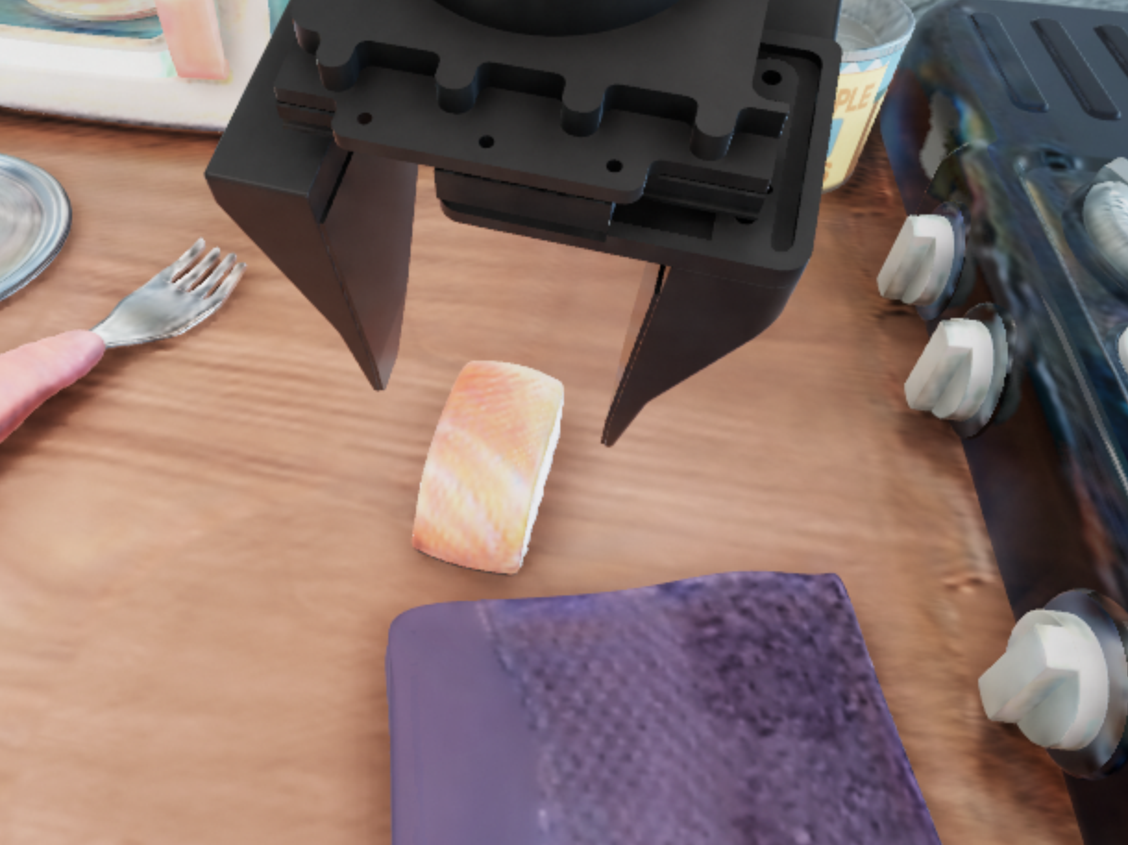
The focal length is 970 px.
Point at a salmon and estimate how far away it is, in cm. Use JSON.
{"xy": [511, 442], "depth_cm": 22.9}
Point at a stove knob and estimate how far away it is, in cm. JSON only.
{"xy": [958, 359], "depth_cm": 26.1}
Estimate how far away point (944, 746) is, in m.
0.212
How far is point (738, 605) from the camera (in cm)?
22.0
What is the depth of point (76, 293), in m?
0.303
